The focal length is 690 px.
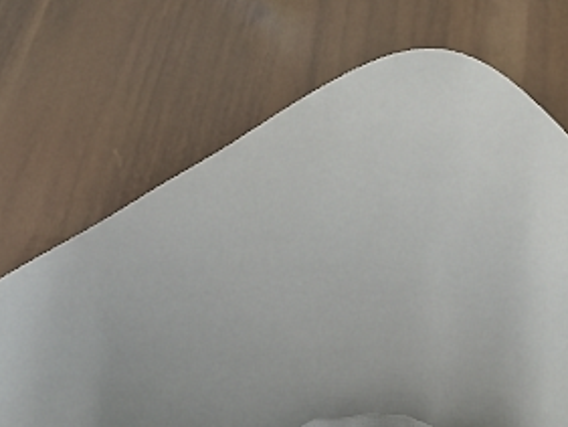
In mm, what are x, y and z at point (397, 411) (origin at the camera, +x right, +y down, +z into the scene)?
(31, 53, 182)

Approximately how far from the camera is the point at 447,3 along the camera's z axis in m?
0.240

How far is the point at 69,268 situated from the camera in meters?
0.196

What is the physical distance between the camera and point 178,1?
25.6 cm

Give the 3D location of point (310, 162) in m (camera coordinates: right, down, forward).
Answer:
(0.008, -0.015, 0.202)

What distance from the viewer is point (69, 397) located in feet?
0.619

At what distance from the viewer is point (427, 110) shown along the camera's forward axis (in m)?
0.199

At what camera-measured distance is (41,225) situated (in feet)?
0.740

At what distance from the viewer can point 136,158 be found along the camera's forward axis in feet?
0.758

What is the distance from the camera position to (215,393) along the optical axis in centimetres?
19.1

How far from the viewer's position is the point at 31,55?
254 millimetres
